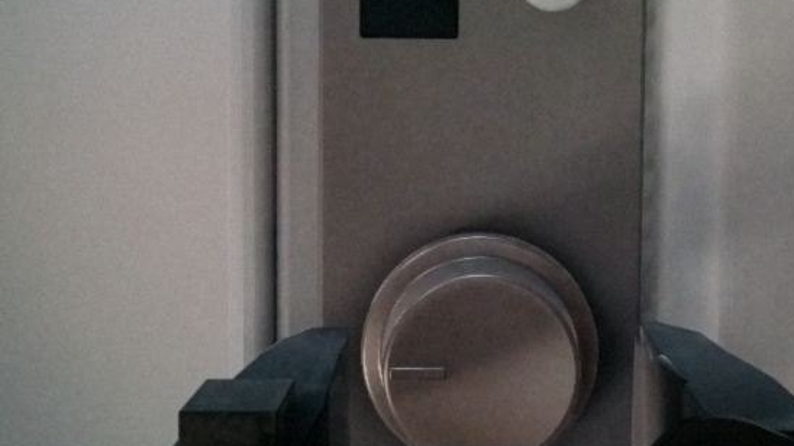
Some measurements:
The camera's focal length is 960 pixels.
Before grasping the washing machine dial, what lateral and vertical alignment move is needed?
right by 0 mm, up by 8 mm
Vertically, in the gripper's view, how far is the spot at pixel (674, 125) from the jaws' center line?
up by 48 mm
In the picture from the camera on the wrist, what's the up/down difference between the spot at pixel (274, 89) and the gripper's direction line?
up by 55 mm
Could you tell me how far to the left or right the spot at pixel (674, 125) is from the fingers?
right by 39 mm
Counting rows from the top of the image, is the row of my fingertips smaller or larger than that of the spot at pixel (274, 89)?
larger
